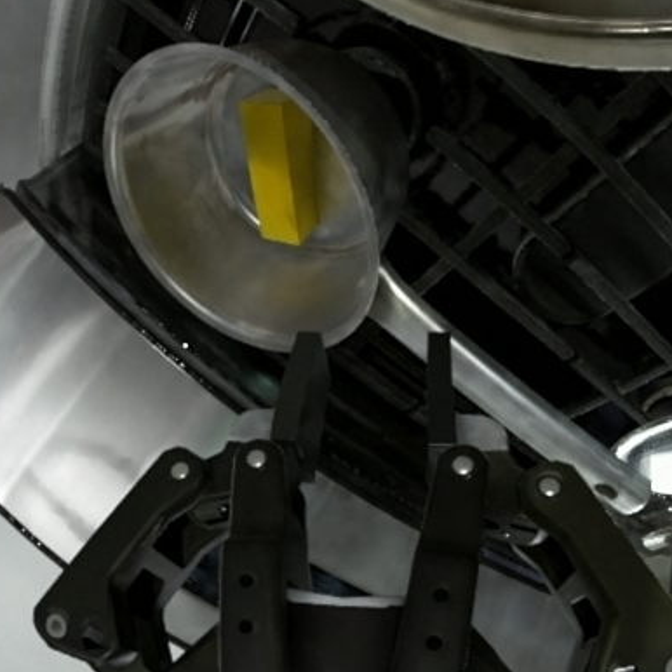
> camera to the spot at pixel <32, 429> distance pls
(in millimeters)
From the viewpoint of this photo, the spot at pixel <32, 429> is 268 mm away.
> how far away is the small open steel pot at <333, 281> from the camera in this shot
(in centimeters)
From the lens, the small open steel pot at <333, 281> is about 25.5 cm away.
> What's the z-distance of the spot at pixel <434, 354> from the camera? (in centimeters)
Along the camera's viewing axis, the spot at pixel <434, 354> is 12.1 cm out.
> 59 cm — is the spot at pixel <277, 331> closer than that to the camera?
Yes.
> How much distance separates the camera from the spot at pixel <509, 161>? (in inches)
From the viewpoint of this photo, the spot at pixel <509, 161> is 10.2 in away.
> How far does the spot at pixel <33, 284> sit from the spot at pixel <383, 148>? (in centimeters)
Going straight from the spot at pixel <383, 148> to the spot at pixel <33, 284> covers 27.6 cm.
